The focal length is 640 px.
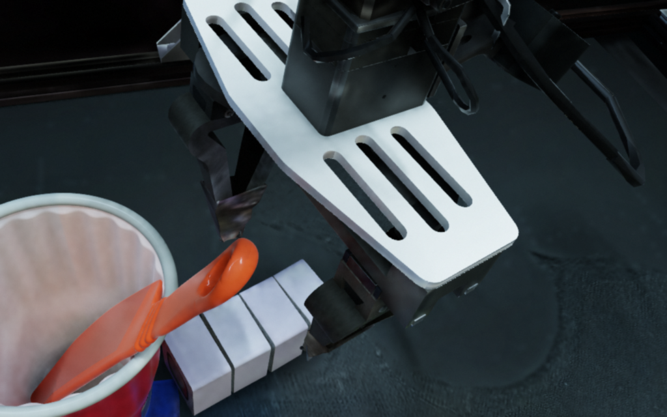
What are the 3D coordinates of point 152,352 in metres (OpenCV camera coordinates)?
(-0.070, 0.055, 0.247)

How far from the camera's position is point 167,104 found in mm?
483

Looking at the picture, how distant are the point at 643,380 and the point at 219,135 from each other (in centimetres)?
32.7

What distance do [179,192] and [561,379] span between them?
27.3 cm

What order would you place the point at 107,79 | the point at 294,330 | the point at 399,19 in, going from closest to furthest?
the point at 399,19
the point at 294,330
the point at 107,79

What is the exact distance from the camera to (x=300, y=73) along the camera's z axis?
0.208 meters

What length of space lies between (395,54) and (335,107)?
0.96 inches

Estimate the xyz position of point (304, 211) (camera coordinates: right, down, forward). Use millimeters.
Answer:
(-20, 2, 440)

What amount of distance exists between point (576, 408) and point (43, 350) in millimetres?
304

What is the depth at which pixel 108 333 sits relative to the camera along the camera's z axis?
28.9 centimetres

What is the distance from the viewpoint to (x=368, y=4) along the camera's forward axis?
0.173 m

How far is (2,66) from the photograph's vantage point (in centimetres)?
46.6

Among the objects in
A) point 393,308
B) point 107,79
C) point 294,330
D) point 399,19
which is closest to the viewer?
point 399,19

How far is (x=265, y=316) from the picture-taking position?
34.6cm

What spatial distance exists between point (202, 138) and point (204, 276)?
7.5cm

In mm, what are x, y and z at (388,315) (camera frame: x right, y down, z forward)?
(22, 43, 255)

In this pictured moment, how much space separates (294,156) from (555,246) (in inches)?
11.98

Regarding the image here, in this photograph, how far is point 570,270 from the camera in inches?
17.38

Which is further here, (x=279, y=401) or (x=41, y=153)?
(x=41, y=153)

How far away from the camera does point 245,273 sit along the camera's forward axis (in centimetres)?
19.1

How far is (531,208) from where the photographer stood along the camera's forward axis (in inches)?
18.54

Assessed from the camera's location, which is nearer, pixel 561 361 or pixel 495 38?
pixel 495 38

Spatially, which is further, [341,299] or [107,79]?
[107,79]
